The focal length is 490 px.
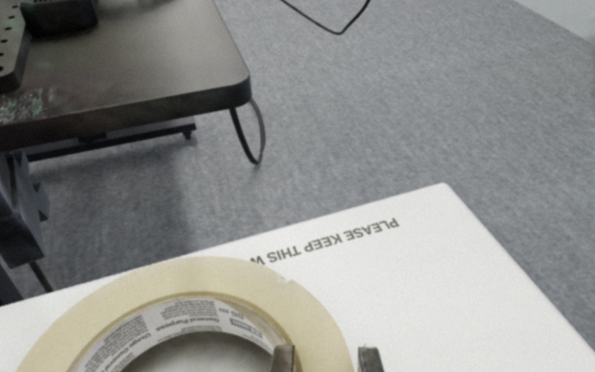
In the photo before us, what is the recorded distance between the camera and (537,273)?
1.120 meters

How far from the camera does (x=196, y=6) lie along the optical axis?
0.467m

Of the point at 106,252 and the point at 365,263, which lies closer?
the point at 365,263

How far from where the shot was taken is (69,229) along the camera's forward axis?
4.324ft

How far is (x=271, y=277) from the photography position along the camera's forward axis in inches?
7.51

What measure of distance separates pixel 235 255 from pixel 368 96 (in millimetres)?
1567

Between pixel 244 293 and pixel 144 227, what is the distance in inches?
46.73

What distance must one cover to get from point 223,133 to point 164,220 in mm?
411

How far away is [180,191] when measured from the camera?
1408 mm

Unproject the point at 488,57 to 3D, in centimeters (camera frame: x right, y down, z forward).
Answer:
(74.8, -50.2, 191.3)

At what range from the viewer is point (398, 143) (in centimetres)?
152.6

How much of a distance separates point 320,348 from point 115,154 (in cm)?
151.6

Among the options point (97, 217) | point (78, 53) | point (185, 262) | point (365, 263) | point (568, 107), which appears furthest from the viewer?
point (568, 107)

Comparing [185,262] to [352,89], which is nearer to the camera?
[185,262]

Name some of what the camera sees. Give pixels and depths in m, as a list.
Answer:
- masking tape [260,308]: 0.181 m
- black block [40,10]: 0.407 m

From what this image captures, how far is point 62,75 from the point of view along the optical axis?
370 millimetres

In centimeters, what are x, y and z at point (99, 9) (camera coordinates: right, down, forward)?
(-18.5, -16.5, 46.9)

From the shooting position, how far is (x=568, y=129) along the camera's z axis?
5.027 feet
